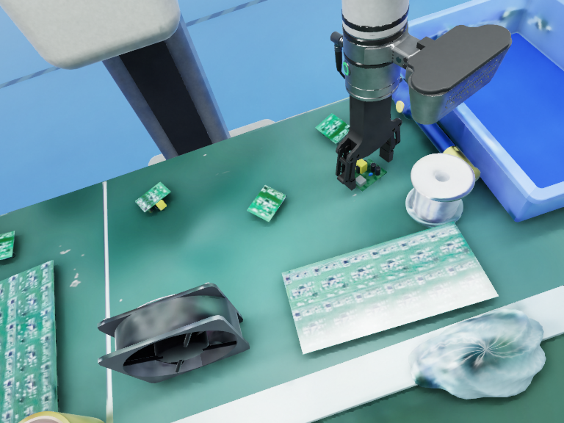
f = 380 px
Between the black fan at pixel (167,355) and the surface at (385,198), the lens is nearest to the black fan at pixel (167,355).
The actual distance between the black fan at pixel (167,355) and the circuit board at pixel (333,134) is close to 15.0 inches.
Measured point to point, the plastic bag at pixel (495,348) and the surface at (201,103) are 28.7 inches apart.
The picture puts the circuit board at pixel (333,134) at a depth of 22.6 inches.
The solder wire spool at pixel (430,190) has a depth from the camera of 17.2 inches.
